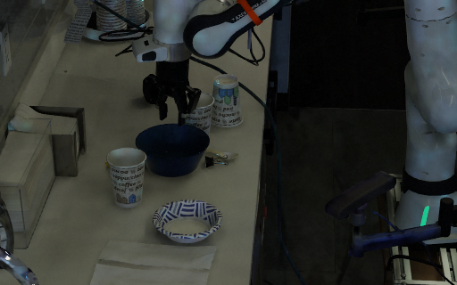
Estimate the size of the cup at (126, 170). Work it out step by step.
Actual span ~ 13.4 cm
Edge pixels: (126, 147), (126, 207)
Span in pixels = 207 - 147 = 60 px
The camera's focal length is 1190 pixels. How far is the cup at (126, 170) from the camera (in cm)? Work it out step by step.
Depth = focal length * actual span / span in pixels = 1190 * 13.4 / 60 = 265.8 cm
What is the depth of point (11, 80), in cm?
285.2
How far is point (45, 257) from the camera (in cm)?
248.4
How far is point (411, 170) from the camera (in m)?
2.647
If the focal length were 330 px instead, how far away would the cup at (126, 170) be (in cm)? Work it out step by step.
Depth = focal length * actual span / span in pixels = 330 * 13.4 / 60 = 73.7 cm
